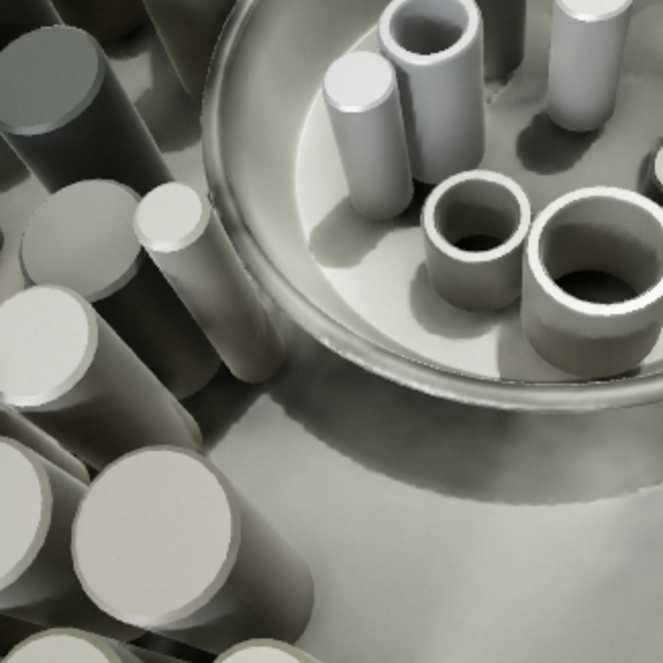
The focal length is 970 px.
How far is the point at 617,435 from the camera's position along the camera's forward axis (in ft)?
1.008

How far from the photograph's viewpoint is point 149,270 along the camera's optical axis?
26.4 centimetres

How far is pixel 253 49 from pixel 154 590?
0.667 ft

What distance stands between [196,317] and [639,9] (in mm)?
207

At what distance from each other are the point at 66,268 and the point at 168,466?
0.238 ft

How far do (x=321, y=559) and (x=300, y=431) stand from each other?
0.138 feet

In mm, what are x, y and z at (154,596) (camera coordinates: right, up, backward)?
(-38, -57, -208)

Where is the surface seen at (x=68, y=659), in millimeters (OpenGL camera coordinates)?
(-57, -70, -207)

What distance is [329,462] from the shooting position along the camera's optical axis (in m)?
0.317

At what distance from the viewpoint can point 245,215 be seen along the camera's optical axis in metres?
0.305

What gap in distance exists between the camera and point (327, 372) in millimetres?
329

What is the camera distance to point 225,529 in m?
0.211

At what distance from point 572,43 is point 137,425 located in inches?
6.92

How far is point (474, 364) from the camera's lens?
0.320 metres

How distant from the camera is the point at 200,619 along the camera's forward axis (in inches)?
8.46

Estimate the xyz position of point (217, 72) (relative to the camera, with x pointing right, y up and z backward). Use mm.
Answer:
(-39, 88, -323)

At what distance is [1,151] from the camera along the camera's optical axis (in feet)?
1.275

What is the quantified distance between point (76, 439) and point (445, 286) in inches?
5.05
